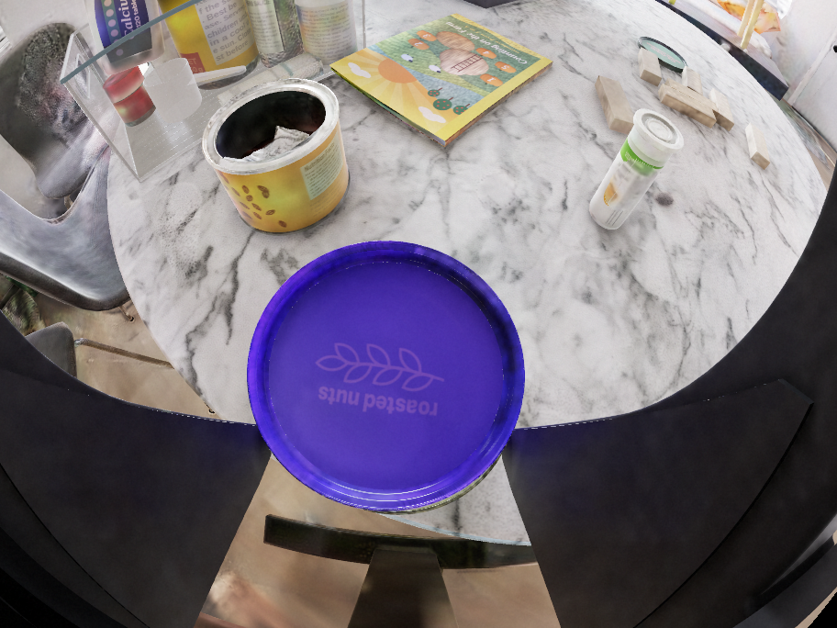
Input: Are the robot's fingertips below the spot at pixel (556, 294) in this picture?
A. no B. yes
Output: B
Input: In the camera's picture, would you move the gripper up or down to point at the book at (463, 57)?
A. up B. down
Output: A
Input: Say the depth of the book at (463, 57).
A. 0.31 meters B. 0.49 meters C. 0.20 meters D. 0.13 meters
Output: A
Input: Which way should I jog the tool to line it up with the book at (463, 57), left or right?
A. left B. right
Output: B
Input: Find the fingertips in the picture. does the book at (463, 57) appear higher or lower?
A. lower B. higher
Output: B
